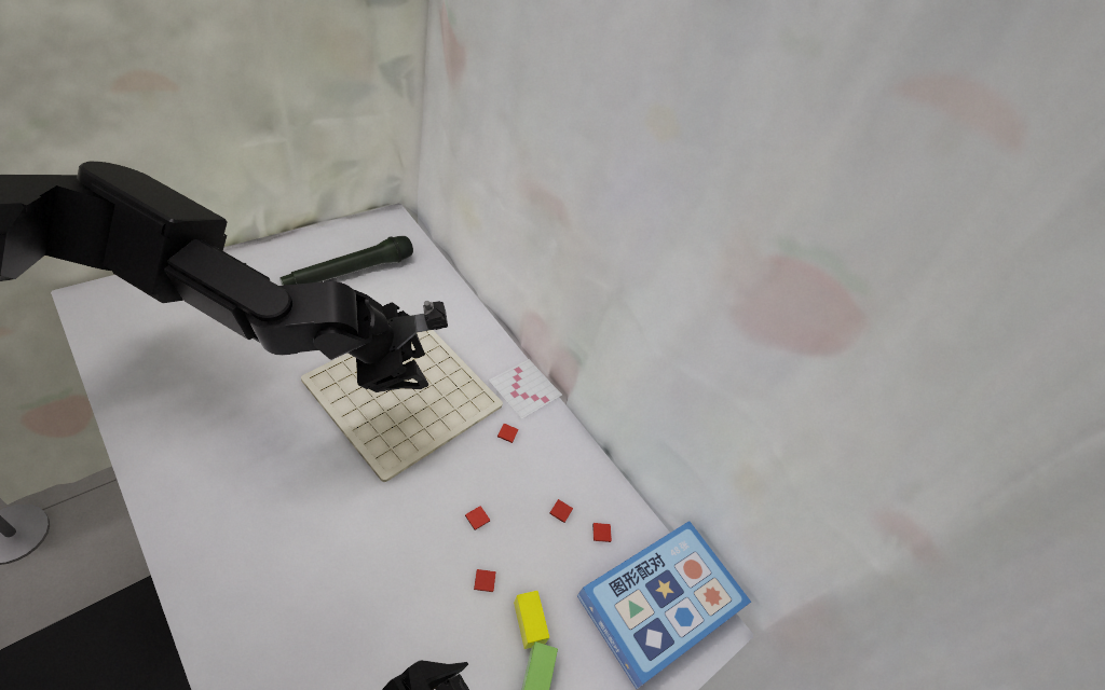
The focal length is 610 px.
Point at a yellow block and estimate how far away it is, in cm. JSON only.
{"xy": [535, 625], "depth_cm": 74.8}
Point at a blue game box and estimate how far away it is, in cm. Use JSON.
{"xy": [664, 575], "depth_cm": 81.9}
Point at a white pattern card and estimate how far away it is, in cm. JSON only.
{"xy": [529, 383], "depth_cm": 102.2}
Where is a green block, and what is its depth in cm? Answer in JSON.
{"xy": [535, 677], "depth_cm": 71.0}
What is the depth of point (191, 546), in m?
0.756
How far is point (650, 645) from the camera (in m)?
0.757
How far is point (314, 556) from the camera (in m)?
0.777
